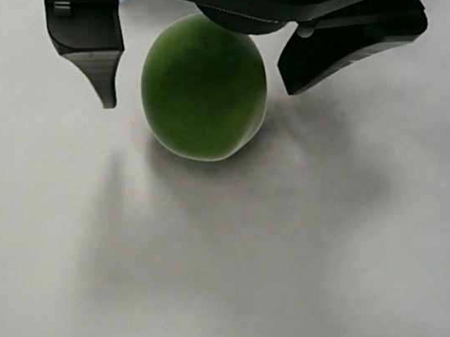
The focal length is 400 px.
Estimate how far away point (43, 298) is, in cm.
20.0
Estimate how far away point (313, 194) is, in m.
0.213
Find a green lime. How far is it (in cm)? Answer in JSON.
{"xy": [224, 100], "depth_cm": 17.7}
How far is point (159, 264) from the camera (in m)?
0.203
